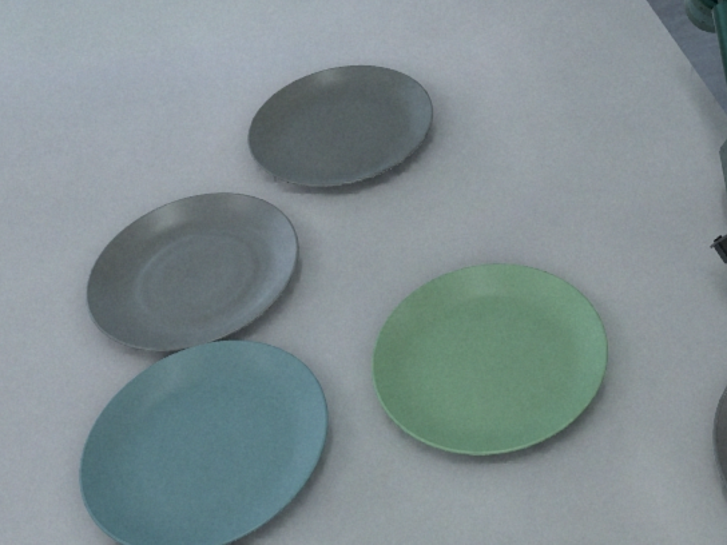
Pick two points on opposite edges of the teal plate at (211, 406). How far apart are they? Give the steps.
True size: about 18.2 cm
Opposite edges: (85, 442), (324, 442)
Size in the image = 324 - 85 = 239 px
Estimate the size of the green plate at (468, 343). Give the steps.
True size: about 18.3 cm
Opposite edges: (371, 359), (608, 359)
Size in the image = 608 - 371 = 237 px
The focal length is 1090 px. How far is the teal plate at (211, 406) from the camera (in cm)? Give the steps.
Distance = focal length * true size / size in the image = 1090 * 18.2 / 239 = 83.0 cm
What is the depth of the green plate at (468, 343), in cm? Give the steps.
Distance = focal length * true size / size in the image = 1090 * 18.3 / 237 = 84.2 cm
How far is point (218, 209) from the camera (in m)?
1.000
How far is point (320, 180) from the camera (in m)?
1.014
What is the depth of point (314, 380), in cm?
83.4
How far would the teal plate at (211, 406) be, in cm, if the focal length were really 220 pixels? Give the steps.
Distance = focal length * true size / size in the image = 220 * 18.2 / 239 = 16.8 cm
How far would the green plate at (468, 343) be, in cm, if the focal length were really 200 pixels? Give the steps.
Distance = focal length * true size / size in the image = 200 * 18.3 / 237 = 15.4 cm
